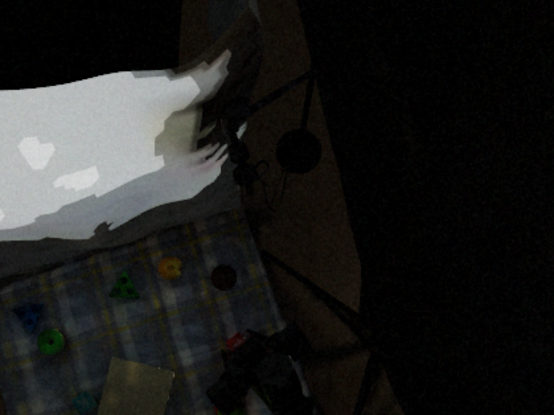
From the lens, the blue triangle seen at (x=35, y=315) is about 170 cm away.
From the lens, the cream square slab seen at (x=144, y=406) is about 163 cm away.
From the lens, the surface at (x=265, y=316) is about 172 cm away.
From the lens, the surface at (x=70, y=268) is about 173 cm away.
